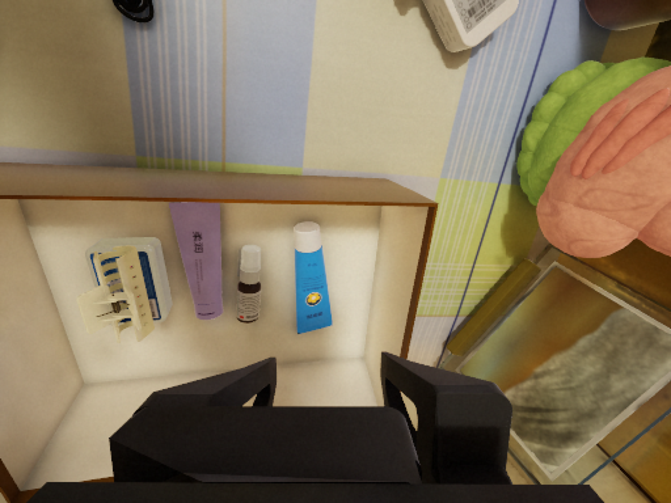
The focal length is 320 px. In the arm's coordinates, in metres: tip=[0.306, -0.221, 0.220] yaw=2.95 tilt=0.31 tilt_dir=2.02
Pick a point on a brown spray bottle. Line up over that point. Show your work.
Brown spray bottle: at (245, 294)
Going straight down, the gripper lands at: (298, 238)
Error right in the image: about -0.059 m
Error up in the image: about -0.059 m
Image right, in the arm's axes = (cos(yaw), sin(yaw)) = (cos(2.95), sin(2.95)) = (-0.982, 0.190)
Image up, in the arm's axes = (-sin(yaw), cos(yaw)) = (-0.190, -0.982)
Move = error right * image right + error up * image up = -0.059 * (-0.982, 0.190) + (-0.059) * (-0.190, -0.982) = (0.069, 0.047) m
Target = tip + move = (0.306, -0.221) + (0.069, 0.047) = (0.375, -0.174) m
Length of the move = sqrt(0.069^2 + 0.047^2) = 0.083 m
Lined up to begin with (within 0.02 m)? 0.083 >= 0.02, so no
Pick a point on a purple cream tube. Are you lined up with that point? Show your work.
Purple cream tube: at (206, 287)
Going straight down, the gripper lands at: (298, 238)
Error right in the image: about -0.096 m
Error up in the image: about -0.046 m
Image right, in the arm's axes = (cos(yaw), sin(yaw)) = (cos(2.95), sin(2.95)) = (-0.982, 0.190)
Image up, in the arm's axes = (-sin(yaw), cos(yaw)) = (-0.190, -0.982)
Move = error right * image right + error up * image up = -0.096 * (-0.982, 0.190) + (-0.046) * (-0.190, -0.982) = (0.103, 0.027) m
Target = tip + move = (0.306, -0.221) + (0.103, 0.027) = (0.409, -0.194) m
Length of the move = sqrt(0.103^2 + 0.027^2) = 0.106 m
Lined up (within 0.02 m)? 0.106 >= 0.02, so no
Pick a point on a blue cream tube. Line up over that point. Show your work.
Blue cream tube: at (311, 265)
Going straight down, the gripper lands at: (298, 238)
Error right in the image: about 0.011 m
Error up in the image: about -0.030 m
Image right, in the arm's axes = (cos(yaw), sin(yaw)) = (cos(2.95), sin(2.95)) = (-0.982, 0.190)
Image up, in the arm's axes = (-sin(yaw), cos(yaw)) = (-0.190, -0.982)
Move = error right * image right + error up * image up = 0.011 * (-0.982, 0.190) + (-0.030) * (-0.190, -0.982) = (-0.005, 0.032) m
Target = tip + move = (0.306, -0.221) + (-0.005, 0.032) = (0.301, -0.189) m
Length of the move = sqrt((-0.005)^2 + 0.032^2) = 0.032 m
Lined up to begin with (within 0.02 m)? 0.032 >= 0.02, so no
